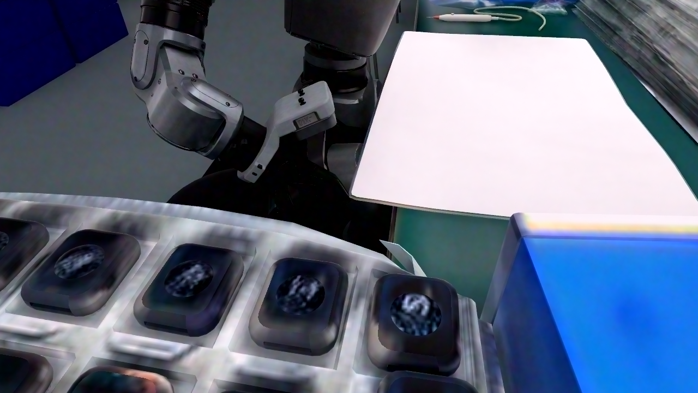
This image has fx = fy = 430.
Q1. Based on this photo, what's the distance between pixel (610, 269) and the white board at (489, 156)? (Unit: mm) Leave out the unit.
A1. 282

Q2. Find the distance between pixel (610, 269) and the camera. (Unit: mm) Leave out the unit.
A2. 173

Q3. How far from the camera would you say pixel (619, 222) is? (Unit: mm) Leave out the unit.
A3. 193

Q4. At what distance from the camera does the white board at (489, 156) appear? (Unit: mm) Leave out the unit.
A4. 443

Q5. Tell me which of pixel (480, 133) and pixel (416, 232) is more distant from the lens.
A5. pixel (480, 133)

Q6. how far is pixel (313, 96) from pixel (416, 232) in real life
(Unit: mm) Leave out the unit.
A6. 150

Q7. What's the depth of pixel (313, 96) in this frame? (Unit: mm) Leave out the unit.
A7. 383

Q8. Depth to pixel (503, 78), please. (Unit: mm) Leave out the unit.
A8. 593

